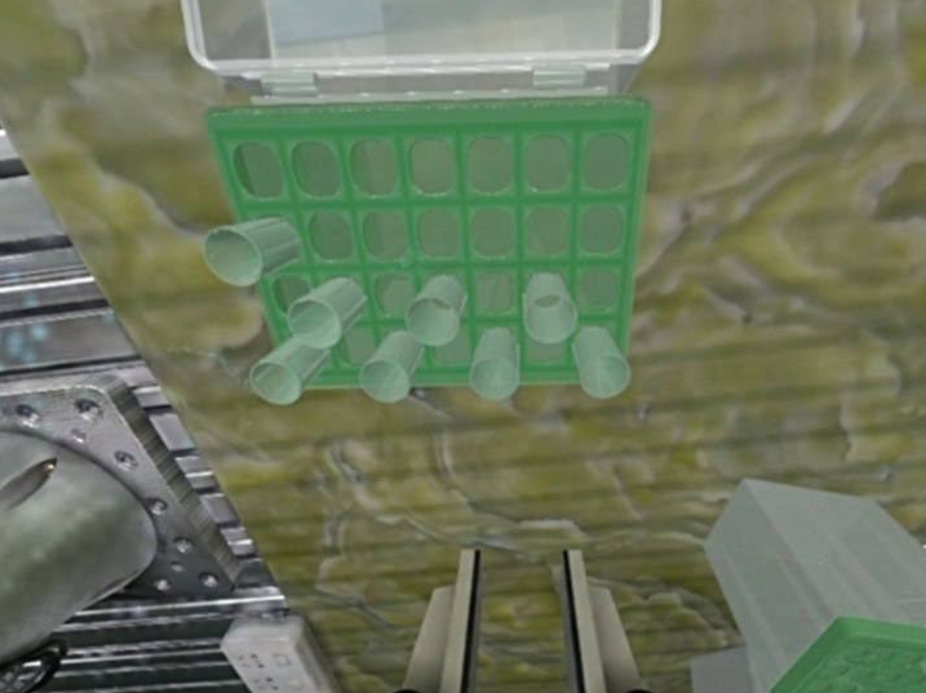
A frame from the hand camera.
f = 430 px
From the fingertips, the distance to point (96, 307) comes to 353 mm.
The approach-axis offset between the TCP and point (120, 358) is 203 mm.
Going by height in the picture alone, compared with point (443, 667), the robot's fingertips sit higher.
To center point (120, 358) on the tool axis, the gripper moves 289 mm left and 29 mm down.
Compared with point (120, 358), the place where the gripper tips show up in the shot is lower.
